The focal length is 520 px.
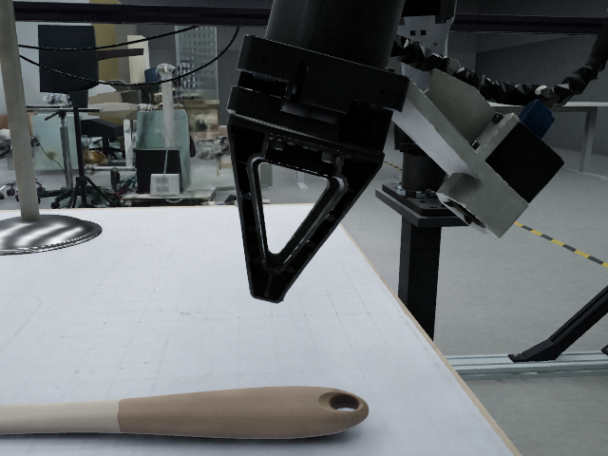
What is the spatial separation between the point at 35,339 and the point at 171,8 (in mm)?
1106

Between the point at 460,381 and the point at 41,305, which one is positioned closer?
the point at 460,381

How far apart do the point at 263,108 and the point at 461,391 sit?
0.623 feet

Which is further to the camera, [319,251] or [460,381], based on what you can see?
[319,251]

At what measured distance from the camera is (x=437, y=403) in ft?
0.902

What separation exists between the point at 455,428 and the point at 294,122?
0.167m

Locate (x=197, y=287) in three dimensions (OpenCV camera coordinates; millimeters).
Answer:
(-90, 50, 436)

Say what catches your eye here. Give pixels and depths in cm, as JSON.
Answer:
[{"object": "slotted spatula", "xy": [199, 407], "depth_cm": 24.1}, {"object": "utensil stand", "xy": [15, 233], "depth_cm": 54.3}]

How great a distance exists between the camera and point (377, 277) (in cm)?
46.1

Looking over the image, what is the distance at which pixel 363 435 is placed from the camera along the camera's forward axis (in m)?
0.248

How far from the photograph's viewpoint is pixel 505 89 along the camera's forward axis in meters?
0.245

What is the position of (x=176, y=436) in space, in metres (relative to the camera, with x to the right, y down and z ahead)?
(-0.061, 0.099, 0.246)

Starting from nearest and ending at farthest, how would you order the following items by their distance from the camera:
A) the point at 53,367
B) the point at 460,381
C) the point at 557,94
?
the point at 557,94 < the point at 53,367 < the point at 460,381

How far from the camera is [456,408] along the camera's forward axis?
0.271 meters

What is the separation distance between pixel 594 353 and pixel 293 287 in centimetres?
150.4

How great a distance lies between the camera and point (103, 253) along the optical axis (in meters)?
0.527

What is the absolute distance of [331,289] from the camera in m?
0.434

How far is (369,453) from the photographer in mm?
236
